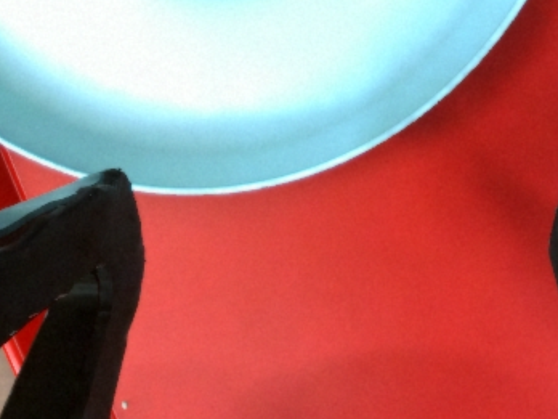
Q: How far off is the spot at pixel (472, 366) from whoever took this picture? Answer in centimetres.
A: 18.5 centimetres.
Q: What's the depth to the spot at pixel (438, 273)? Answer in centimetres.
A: 17.7 centimetres.
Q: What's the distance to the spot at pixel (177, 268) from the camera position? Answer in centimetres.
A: 18.6 centimetres.
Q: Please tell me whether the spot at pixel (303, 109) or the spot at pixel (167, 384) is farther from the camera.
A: The spot at pixel (167, 384).
